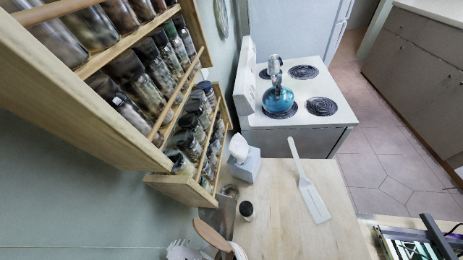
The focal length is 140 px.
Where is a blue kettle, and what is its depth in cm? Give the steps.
Position in the image: (272, 102)
Edge pixels: (266, 89), (293, 101)
Span in the image = sqrt((293 - 266)**2 + (101 - 89)**2) = 30 px
True span ~ 17.3 cm
Depth = focal length * true span / span in the image = 140 * 17.3 / 30 = 80.7 cm
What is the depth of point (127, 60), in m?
0.17
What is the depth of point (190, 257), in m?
0.34
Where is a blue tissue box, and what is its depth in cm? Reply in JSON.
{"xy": [245, 154], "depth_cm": 55.9}
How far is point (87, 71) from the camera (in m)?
0.14
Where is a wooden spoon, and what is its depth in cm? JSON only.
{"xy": [213, 241], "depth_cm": 31.7}
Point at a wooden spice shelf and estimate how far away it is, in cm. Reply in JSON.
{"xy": [22, 91], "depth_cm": 10.6}
